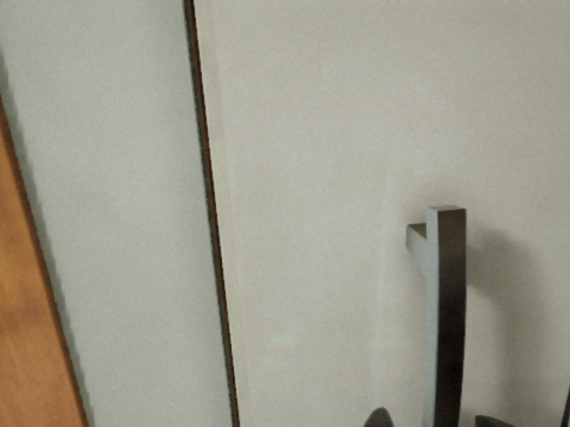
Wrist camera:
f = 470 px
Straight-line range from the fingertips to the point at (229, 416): 0.067 meters.
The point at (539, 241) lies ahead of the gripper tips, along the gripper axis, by 0.009 meters.
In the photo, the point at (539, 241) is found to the right of the gripper.
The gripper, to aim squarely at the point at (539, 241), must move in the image up.
